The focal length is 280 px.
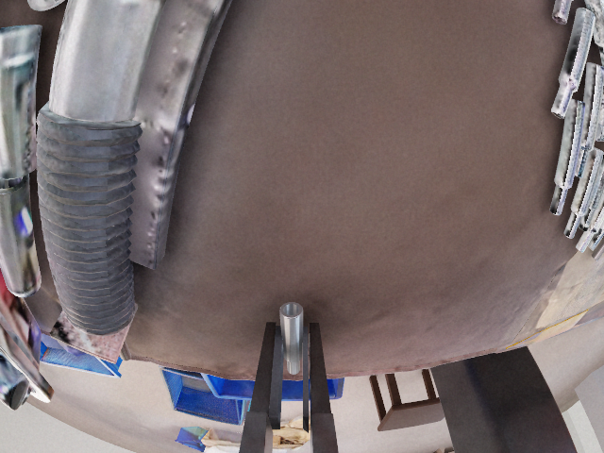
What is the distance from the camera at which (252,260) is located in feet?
0.349

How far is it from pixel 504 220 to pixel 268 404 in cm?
11.6

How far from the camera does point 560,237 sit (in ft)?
0.331

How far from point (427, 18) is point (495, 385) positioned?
1.658ft

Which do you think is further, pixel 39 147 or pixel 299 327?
pixel 299 327

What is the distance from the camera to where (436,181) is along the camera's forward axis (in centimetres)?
8.9

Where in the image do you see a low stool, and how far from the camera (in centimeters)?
(413, 411), 80.6 centimeters

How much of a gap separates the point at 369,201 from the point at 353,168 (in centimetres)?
1.3

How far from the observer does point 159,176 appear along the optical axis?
0.076 metres

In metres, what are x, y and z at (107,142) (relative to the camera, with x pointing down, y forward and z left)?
(-0.022, 0.058, 0.051)

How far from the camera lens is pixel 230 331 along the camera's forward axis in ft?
0.425

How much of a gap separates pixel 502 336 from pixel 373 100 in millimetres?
167

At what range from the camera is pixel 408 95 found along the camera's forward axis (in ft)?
0.245

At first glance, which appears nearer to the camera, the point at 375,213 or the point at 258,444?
the point at 258,444

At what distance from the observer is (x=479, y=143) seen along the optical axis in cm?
8.1

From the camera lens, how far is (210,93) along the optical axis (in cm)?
7.5

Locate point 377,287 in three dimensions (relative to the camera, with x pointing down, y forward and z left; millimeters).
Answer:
(26, 113, -32)

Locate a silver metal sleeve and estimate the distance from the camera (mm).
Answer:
(293, 356), 111 mm

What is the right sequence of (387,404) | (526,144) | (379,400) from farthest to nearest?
(387,404)
(379,400)
(526,144)
